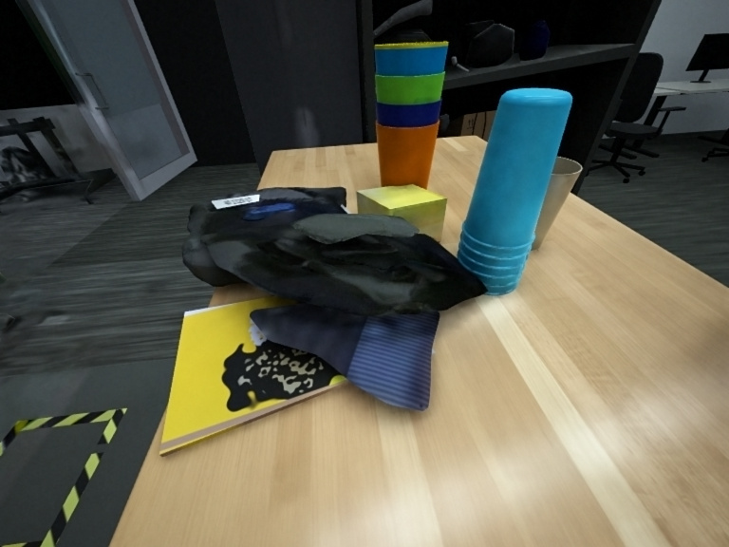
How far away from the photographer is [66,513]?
102.1 centimetres

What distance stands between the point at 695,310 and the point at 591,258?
0.354ft

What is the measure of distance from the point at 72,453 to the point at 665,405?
1.826 meters

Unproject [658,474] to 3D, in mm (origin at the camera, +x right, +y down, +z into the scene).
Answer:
(200, 137, 197)

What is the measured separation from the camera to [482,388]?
0.249 metres

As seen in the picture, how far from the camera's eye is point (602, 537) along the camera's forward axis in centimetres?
17.4

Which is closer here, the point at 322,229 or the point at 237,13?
the point at 322,229

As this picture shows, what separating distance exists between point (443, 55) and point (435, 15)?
1236 mm

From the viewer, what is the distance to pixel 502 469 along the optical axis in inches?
7.98

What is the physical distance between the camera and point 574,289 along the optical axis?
0.339 metres

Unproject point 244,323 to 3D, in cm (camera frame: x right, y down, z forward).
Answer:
(-12.9, 5.4, 31.2)

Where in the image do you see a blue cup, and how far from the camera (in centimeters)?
(432, 52), 32.8 centimeters

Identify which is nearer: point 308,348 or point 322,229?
point 308,348

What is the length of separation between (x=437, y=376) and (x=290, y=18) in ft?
3.373

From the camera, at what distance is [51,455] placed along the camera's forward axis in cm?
117.4

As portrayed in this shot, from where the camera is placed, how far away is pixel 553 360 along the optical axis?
0.268m

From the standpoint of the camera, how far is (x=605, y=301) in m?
0.322

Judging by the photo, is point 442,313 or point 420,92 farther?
point 420,92
